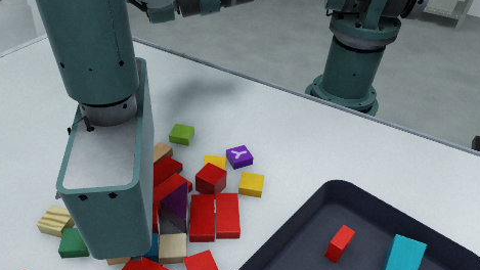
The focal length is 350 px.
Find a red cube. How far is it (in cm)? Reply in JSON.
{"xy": [209, 175], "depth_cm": 42.9}
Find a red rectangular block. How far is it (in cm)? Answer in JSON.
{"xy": [223, 205], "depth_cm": 41.6}
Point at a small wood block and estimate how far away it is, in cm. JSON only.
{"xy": [171, 244], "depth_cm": 37.4}
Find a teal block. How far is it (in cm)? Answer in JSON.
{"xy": [402, 258], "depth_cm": 36.3}
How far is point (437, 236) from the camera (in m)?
0.376
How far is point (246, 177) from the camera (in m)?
0.451
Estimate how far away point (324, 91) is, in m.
0.722
